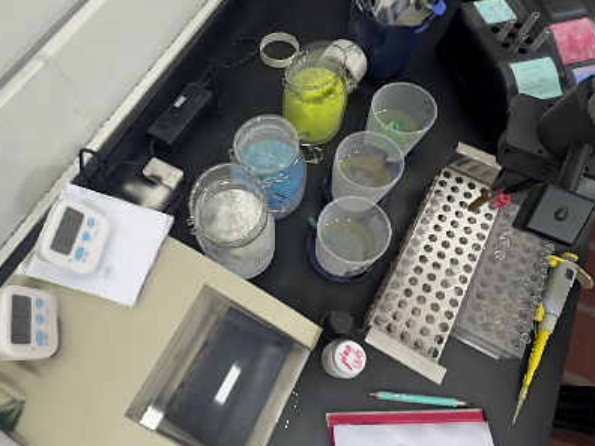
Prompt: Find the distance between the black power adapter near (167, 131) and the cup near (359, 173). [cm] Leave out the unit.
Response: 34.3

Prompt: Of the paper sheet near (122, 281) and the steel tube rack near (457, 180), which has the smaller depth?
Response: paper sheet

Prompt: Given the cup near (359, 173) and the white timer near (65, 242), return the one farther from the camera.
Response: cup

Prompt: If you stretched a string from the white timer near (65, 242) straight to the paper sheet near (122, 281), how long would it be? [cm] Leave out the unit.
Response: 6.6

